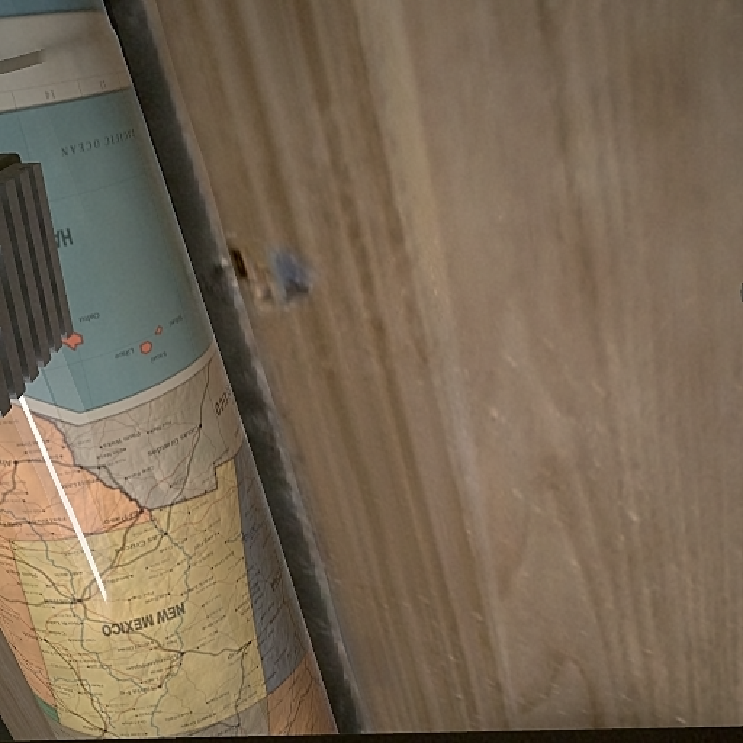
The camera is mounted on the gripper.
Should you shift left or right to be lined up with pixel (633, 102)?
Right.
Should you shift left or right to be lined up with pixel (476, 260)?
Right.
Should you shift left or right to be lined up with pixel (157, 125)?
Left.
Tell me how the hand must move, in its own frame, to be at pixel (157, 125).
Left by 2.7 inches, down by 0.6 inches, forward by 5.9 inches.
